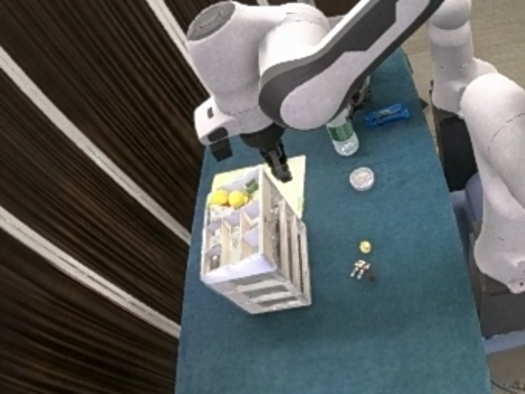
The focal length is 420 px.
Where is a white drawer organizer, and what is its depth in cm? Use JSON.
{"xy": [270, 286], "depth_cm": 82.1}
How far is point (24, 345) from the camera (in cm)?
79.7
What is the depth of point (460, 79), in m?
0.953
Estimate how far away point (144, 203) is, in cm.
150.7
